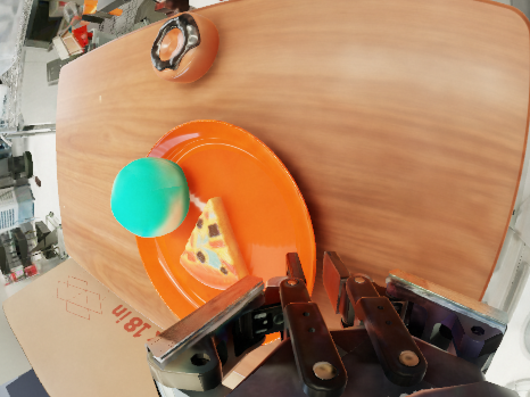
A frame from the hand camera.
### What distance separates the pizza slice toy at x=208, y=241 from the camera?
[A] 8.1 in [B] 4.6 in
A

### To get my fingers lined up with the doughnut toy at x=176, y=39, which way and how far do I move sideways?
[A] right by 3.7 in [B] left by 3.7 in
B

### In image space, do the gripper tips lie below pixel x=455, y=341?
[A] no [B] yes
A

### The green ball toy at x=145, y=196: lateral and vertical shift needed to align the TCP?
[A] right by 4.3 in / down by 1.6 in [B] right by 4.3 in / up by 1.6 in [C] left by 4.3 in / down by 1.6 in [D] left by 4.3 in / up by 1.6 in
D

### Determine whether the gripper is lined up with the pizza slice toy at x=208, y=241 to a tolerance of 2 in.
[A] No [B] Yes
A

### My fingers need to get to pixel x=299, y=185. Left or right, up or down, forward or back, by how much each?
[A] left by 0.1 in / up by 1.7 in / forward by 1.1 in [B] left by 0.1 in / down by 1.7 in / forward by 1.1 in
A

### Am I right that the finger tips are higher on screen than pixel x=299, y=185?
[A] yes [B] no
B

